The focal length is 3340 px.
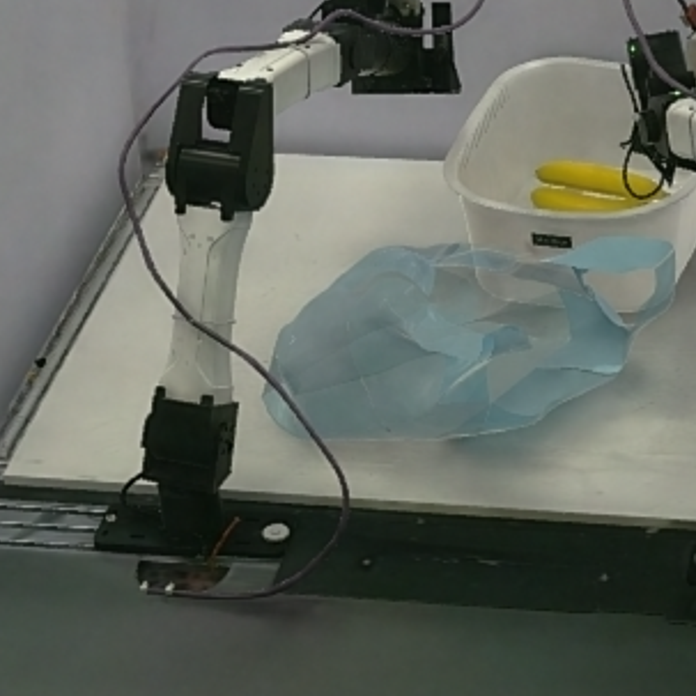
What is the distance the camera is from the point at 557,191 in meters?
3.856

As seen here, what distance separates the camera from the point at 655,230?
3.628 metres

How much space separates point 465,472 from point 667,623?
1.121 feet

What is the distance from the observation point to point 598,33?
3889 mm

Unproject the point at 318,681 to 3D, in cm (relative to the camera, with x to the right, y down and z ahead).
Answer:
(-2.8, 31.7, 318.7)

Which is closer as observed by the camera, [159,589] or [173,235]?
[159,589]

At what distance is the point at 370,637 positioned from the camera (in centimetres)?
323.8

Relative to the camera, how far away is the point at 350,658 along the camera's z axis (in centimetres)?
321.3

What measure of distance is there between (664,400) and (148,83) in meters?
0.872

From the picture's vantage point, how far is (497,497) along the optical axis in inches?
134.69

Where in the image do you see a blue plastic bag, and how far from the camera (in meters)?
(405, 320), 3.391 meters

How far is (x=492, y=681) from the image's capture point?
3163 mm

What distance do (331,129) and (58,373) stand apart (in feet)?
1.787

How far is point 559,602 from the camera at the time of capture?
128.13 inches

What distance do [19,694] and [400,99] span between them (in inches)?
42.46

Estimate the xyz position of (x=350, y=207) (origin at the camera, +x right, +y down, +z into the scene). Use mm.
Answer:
(3, -165, 3951)
